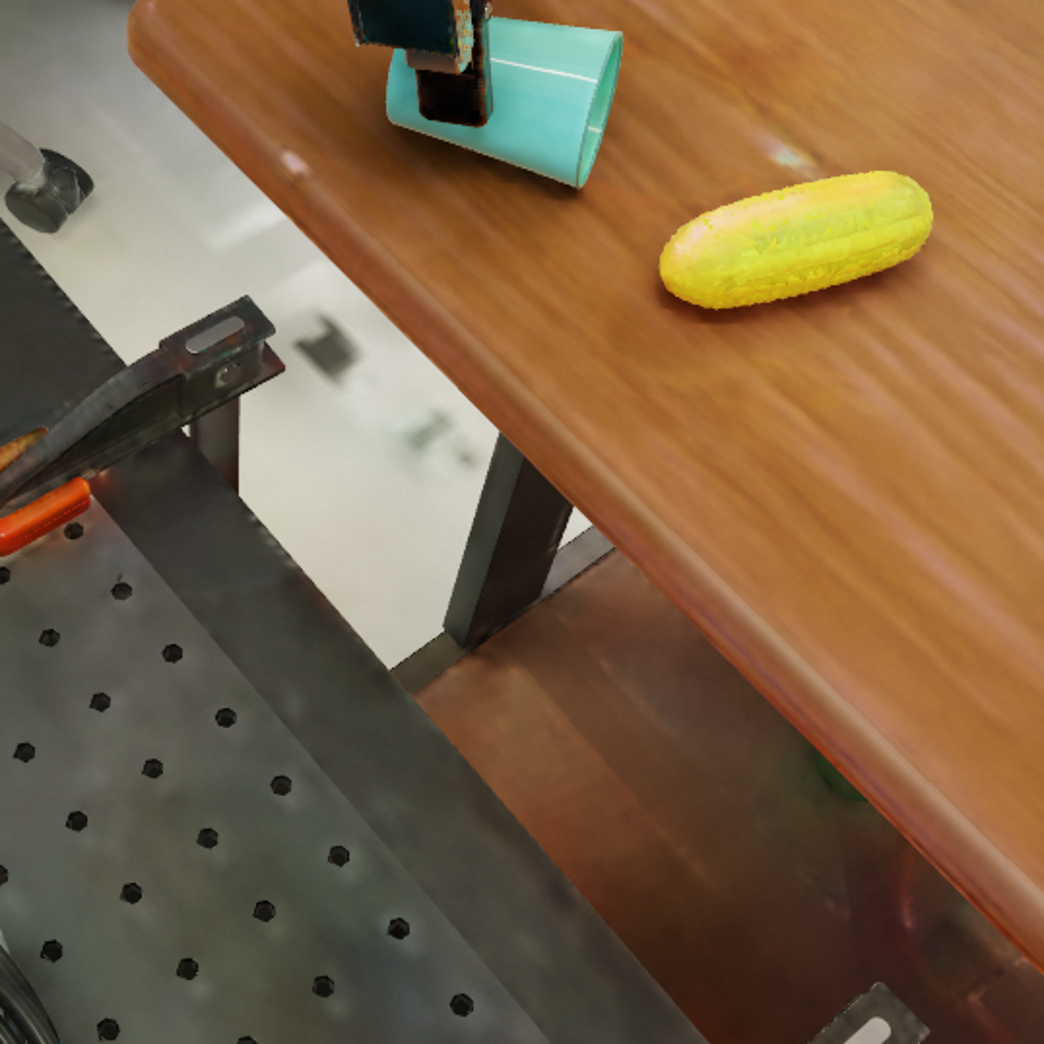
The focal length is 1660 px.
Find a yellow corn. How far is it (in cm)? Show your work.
Pixel: (738, 261)
Endpoints: (660, 274), (931, 206)
Apparent span = √((931 − 660)² + (274 − 206)²) = 279 px
Actual span ≈ 8.8 cm
Depth = focal length × actual span / apparent span = 1660 × 8.8 / 279 = 52.4 cm
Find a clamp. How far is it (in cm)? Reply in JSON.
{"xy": [94, 437], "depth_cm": 49.4}
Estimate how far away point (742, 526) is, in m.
0.476
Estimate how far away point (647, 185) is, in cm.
54.8
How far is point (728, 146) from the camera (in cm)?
56.0
